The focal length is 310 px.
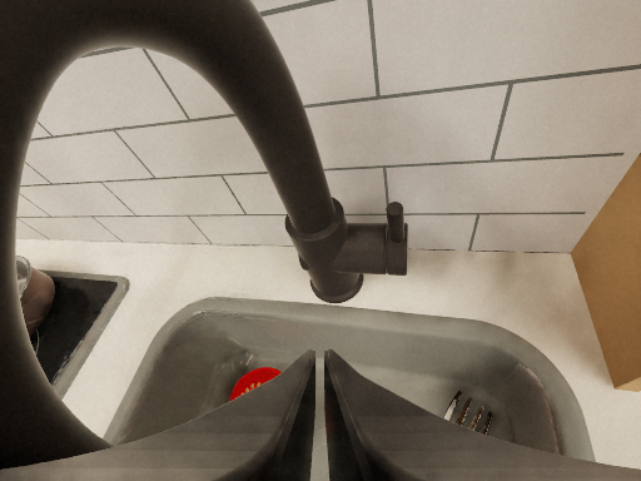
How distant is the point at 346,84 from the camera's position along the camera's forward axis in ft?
0.42

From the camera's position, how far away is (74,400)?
20.2cm

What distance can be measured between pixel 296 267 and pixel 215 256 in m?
0.07

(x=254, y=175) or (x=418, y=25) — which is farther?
(x=254, y=175)

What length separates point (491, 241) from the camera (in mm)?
189

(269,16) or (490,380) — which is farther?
(490,380)

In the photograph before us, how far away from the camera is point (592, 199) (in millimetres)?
151

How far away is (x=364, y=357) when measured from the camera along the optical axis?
0.22 meters

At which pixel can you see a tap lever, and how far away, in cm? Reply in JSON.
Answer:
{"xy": [392, 256], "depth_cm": 15.7}

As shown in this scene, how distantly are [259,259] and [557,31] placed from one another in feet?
0.67

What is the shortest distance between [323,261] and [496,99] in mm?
105

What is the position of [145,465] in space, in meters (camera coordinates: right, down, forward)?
(-0.012, 0.016, 0.022)

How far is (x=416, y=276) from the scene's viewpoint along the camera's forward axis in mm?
199

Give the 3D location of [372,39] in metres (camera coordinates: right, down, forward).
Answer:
(0.019, -0.074, 0.113)

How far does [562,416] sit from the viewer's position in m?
0.14

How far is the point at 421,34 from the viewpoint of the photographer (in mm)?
109

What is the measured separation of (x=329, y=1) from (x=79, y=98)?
142mm

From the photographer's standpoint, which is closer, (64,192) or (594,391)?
(594,391)
